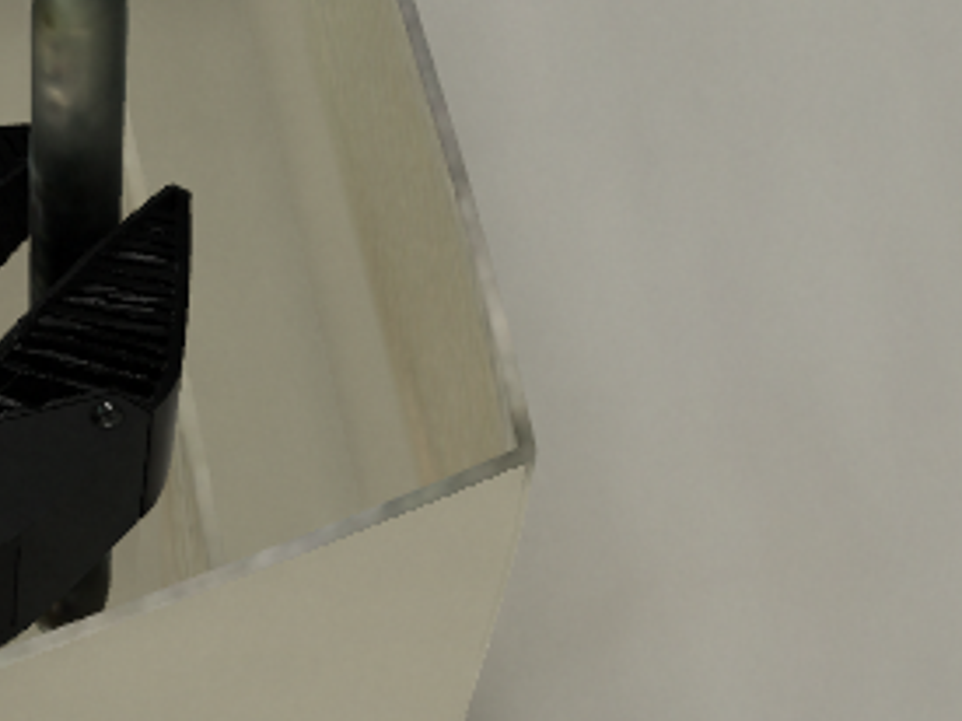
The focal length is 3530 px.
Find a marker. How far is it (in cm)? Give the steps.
Position in the image: (71, 110)
Opposite edges: (31, 121), (125, 123)
Size in pixels = √((125 − 31)² + (123 − 121)²) = 94 px
Real size ≈ 1.4 cm
Depth = focal length × real size ÷ size in pixels = 3530 × 1.4 ÷ 94 = 52.6 cm
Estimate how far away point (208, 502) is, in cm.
60.1
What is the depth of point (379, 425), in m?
0.686
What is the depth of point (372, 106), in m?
0.667
